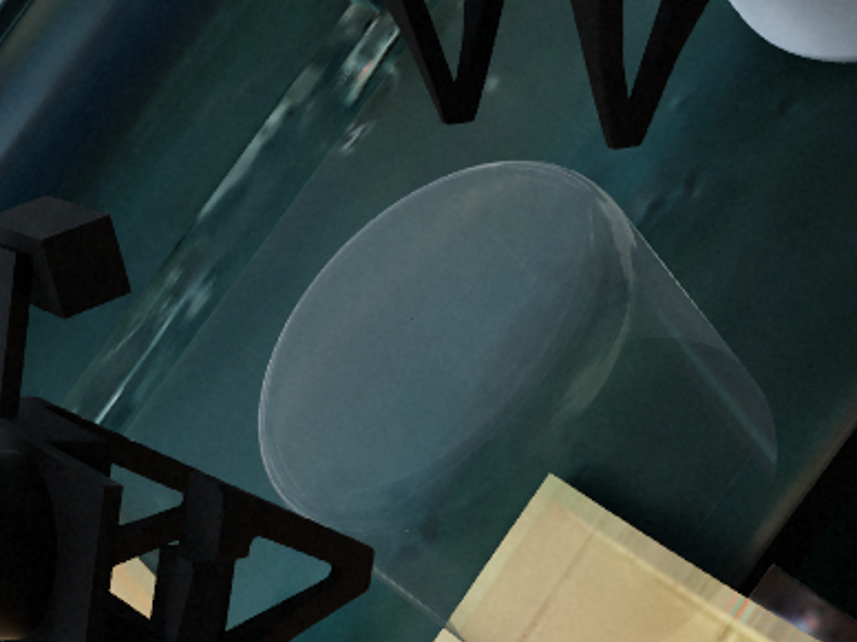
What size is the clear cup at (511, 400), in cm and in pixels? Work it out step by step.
Physical size ≈ 19.2 cm
Edge pixels: (331, 258), (731, 575)
Size in pixels = sqrt((731 - 331)^2 + (575 - 258)^2) = 510 px
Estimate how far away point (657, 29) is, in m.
0.550
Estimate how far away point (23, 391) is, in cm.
96.4
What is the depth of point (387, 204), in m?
0.830
